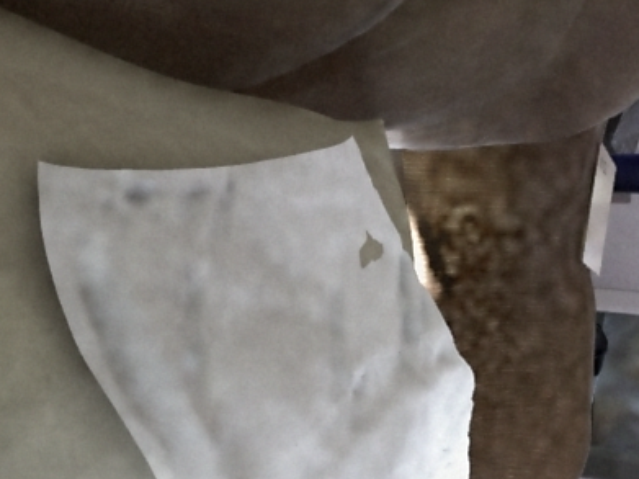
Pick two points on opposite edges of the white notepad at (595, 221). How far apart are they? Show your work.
Real size: about 19.3 cm
Opposite edges: (588, 269), (606, 152)
Size in the image = sqrt((606 - 588)^2 + (269 - 152)^2) = 118 px
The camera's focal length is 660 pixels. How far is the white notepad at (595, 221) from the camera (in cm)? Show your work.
Distance = focal length * real size / size in the image = 660 * 19.3 / 118 = 107.9 cm
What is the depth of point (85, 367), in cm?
19.6
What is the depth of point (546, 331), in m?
0.978
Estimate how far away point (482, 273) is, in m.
0.982
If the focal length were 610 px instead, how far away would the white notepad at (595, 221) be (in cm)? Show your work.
Distance = focal length * real size / size in the image = 610 * 19.3 / 118 = 99.8 cm
